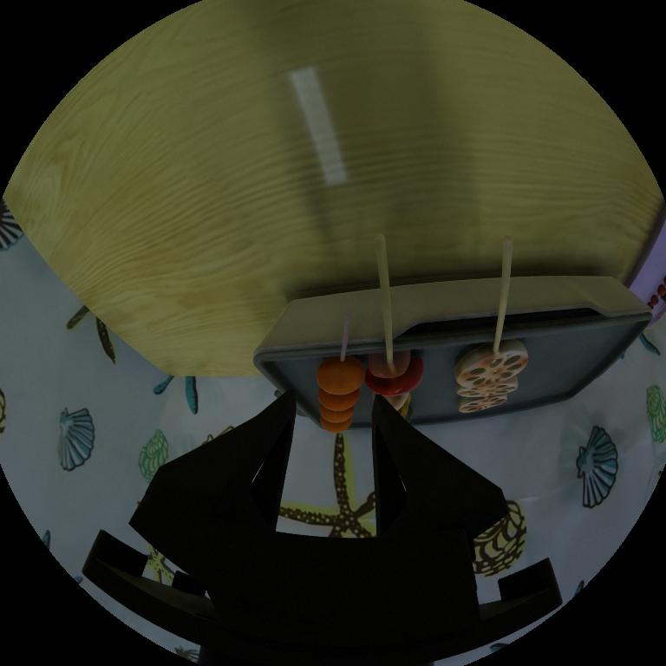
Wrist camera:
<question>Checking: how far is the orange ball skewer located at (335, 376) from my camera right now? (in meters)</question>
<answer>0.145</answer>
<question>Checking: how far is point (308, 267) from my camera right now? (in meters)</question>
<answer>0.189</answer>
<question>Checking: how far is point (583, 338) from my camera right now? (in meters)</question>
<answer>0.132</answer>
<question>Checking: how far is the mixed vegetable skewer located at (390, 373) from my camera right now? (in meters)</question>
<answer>0.142</answer>
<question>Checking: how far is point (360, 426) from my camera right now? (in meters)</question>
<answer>0.293</answer>
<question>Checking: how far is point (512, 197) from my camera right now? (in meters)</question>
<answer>0.118</answer>
